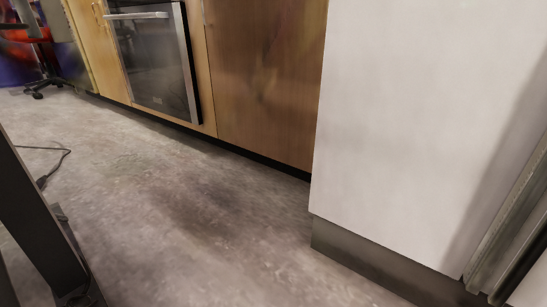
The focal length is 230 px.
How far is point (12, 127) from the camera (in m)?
1.401
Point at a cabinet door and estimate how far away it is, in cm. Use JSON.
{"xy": [108, 60], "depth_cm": 134.9}
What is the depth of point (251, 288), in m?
0.536
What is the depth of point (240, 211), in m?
0.760
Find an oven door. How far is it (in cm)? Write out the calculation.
Position in the image: (150, 77)
Endpoints: (143, 5), (159, 111)
Apparent size = √((159 − 143)² + (111 − 5)²) = 107 px
True size ≈ 46.0 cm
Depth = focal length × true size ÷ apparent size = 230 × 46.0 ÷ 107 = 98.9 cm
